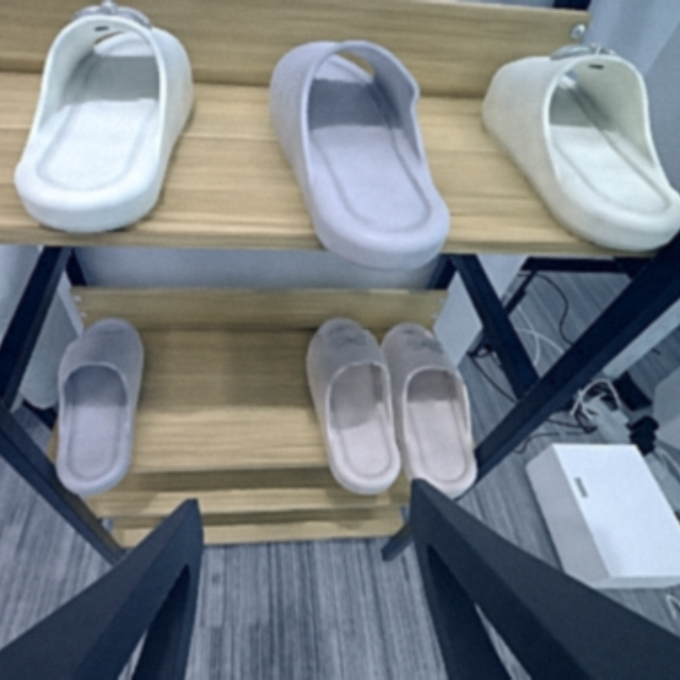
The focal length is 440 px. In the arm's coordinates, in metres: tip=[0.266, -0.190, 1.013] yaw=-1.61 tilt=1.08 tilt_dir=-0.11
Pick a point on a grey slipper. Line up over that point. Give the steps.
Grey slipper: at (353, 153)
Where the gripper would land: (251, 671)
Error right in the picture ≈ 0.055 m
Error up in the picture ≈ 0.275 m
Picture right, in the arm's axes = (cos(yaw), sin(yaw)) = (cos(-1.61), sin(-1.61)) = (-0.039, -0.999)
Picture up, in the arm's axes = (-sin(yaw), cos(yaw)) = (0.999, -0.039)
Move = error right * picture right + error up * picture up = 0.055 * (-0.039, -0.999) + 0.275 * (0.999, -0.039) = (0.273, -0.066) m
New position = tip + move = (0.266, -0.190) + (0.273, -0.066) = (0.539, -0.256) m
Length of the move = sqrt(0.273^2 + (-0.066)^2) = 0.281 m
Lined up to begin with (within 0.02 m)? 0.281 >= 0.02, so no
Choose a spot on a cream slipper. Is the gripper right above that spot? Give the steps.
Cream slipper: at (94, 107)
Where the gripper would land: (251, 671)
Error right in the picture ≈ -0.140 m
Error up in the picture ≈ 0.316 m
Picture right, in the arm's axes = (cos(yaw), sin(yaw)) = (cos(-1.61), sin(-1.61)) = (-0.039, -0.999)
Picture up, in the arm's axes = (-sin(yaw), cos(yaw)) = (0.999, -0.039)
Move = error right * picture right + error up * picture up = -0.140 * (-0.039, -0.999) + 0.316 * (0.999, -0.039) = (0.321, 0.128) m
New position = tip + move = (0.266, -0.190) + (0.321, 0.128) = (0.587, -0.062) m
Length of the move = sqrt(0.321^2 + 0.128^2) = 0.346 m
Lined up (within 0.02 m)? 0.346 >= 0.02, so no
